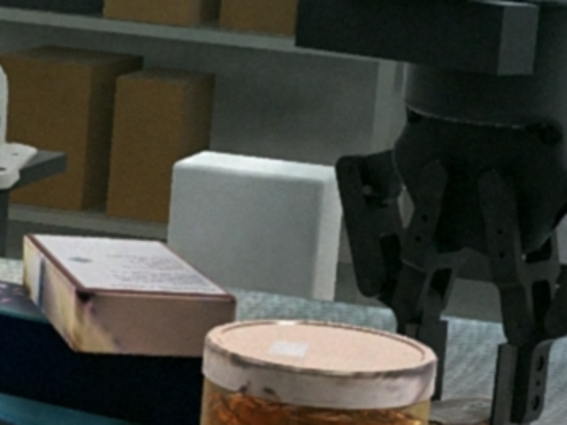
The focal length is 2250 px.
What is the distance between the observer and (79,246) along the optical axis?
916 mm

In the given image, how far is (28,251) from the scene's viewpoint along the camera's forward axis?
92.4cm

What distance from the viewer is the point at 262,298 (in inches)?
46.52

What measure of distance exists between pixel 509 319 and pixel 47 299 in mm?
182

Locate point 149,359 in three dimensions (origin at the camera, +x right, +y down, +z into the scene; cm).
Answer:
(-5.1, 5.6, 86.0)

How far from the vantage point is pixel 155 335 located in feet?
2.744

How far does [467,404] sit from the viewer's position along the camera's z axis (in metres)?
0.921

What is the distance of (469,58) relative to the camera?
81.1 cm

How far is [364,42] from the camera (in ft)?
2.747

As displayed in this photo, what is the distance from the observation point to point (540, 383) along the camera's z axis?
89.4cm

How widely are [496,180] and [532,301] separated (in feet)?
0.165

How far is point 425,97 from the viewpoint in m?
0.872

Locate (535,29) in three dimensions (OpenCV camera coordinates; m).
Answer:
(0.092, -0.067, 0.821)

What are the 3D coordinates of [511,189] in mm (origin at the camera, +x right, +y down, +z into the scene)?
(89, -9, 877)
